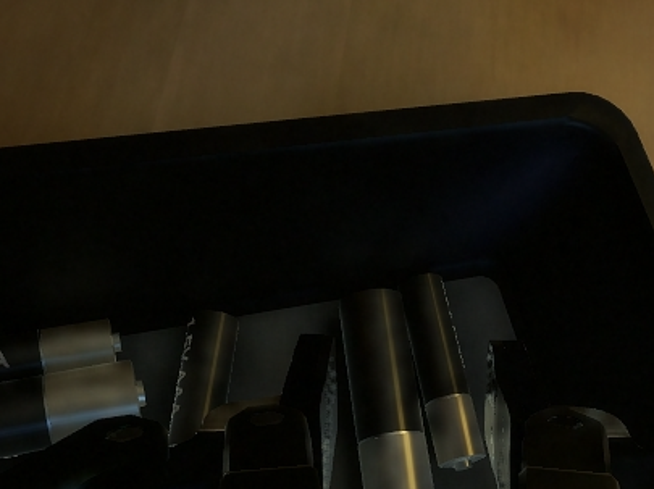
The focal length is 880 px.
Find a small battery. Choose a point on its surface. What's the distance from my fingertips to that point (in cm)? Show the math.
Where the fingertips would meet: pixel (410, 382), depth ≈ 17.6 cm
Small battery: pixel (425, 326), depth ≈ 19.2 cm
Ahead = object depth - fingertip depth = 19.2 - 17.6 = 1.6 cm
Right of the fingertips ≈ 0.3 cm
Down from the fingertips ≈ -1.0 cm
Straight-line distance = √(ahead² + right² + down²) = √(1.6² + 0.3² + (-1.0)²) = 1.9 cm
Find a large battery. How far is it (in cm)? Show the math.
Position in the image: (391, 431)
Edge pixels: (353, 414), (419, 403)
Apparent span = √((419 - 353)² + (414 - 403)²) = 67 px
Physical span ≈ 1.4 cm
Distance from the camera = focal length × physical span / apparent span = 880 × 1.4 / 67 = 18.4 cm
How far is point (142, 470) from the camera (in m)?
0.119
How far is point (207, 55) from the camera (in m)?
0.223
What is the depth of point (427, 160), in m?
0.173
